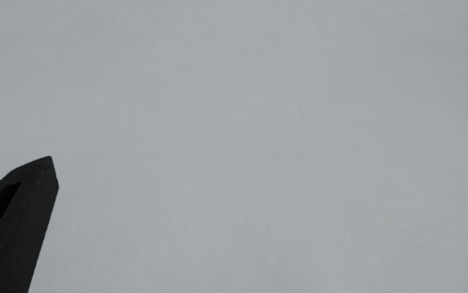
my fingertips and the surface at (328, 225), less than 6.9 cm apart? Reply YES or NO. NO
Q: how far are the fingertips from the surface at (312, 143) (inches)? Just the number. 5.5
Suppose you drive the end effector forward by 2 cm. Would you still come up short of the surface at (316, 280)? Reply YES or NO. YES
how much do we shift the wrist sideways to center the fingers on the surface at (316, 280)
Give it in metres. right by 0.024
